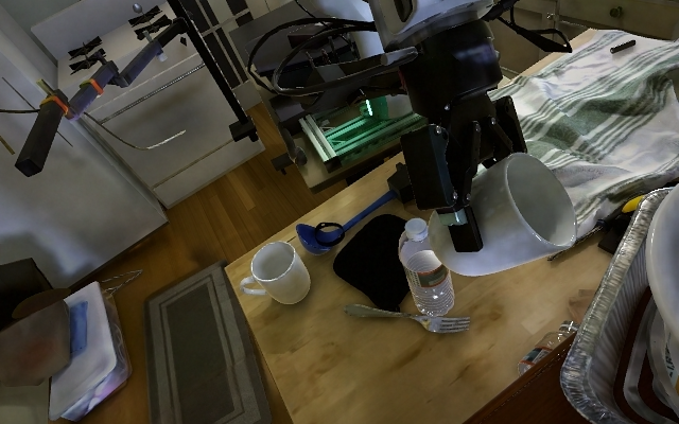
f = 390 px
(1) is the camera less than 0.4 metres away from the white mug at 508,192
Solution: yep
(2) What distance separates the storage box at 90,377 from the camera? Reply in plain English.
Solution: The storage box at 90,377 sits about 1.735 metres away.
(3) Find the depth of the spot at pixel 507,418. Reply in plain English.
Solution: 0.373 metres or so.
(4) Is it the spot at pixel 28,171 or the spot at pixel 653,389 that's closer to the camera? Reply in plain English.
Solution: The spot at pixel 653,389 is in front.
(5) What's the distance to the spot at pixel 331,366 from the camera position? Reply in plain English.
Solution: Estimated at 0.623 metres.
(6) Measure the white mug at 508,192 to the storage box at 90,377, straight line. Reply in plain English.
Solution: Roughly 2.038 metres in a straight line.
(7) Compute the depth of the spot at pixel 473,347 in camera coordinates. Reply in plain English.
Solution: I'd say 0.578 metres.
